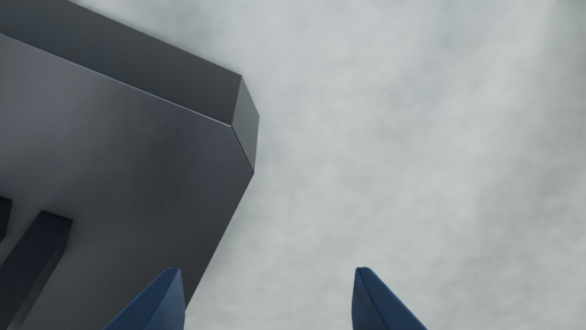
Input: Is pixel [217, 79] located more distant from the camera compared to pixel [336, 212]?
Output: nope
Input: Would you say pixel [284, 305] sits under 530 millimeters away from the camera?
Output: nope
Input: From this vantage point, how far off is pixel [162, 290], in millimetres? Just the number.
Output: 93
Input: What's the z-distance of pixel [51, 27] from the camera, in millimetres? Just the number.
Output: 696
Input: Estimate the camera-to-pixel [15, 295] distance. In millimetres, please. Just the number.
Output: 629
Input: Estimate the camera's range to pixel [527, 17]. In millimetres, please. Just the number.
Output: 872
